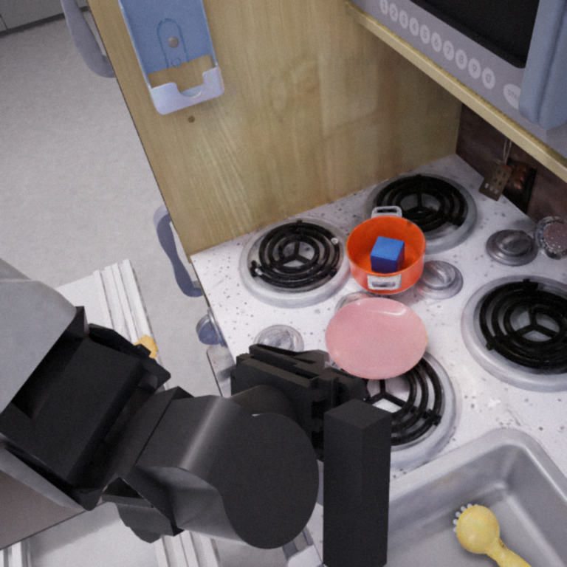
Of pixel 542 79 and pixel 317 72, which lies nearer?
pixel 542 79

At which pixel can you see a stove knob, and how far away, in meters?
[440,272], 0.584 meters

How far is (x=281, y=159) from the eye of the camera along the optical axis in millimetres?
634

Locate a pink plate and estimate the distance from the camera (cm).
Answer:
(396,346), 52.9 cm

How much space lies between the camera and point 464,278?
0.600 meters

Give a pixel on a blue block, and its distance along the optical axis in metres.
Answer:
(393, 254), 0.590 metres

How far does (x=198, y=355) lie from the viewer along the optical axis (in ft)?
4.335

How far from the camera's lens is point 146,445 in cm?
25.4

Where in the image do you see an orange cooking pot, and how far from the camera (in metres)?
[362, 260], 0.630 metres

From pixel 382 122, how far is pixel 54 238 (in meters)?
1.308

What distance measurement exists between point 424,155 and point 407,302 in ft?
0.782

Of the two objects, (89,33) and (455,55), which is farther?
(89,33)

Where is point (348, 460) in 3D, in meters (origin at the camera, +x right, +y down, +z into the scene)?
(0.033, 0.089, 0.276)

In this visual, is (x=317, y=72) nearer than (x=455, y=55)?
No

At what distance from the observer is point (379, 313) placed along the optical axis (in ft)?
1.830

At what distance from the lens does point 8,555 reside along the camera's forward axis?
398 millimetres

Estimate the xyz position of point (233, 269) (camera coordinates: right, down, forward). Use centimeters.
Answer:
(-6.0, -1.6, 65.5)

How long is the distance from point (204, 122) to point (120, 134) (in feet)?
5.178

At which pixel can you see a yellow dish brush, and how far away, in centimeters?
[480,526], 47.1 centimeters

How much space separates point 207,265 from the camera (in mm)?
665

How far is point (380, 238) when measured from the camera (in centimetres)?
60.7

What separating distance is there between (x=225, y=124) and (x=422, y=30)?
224mm
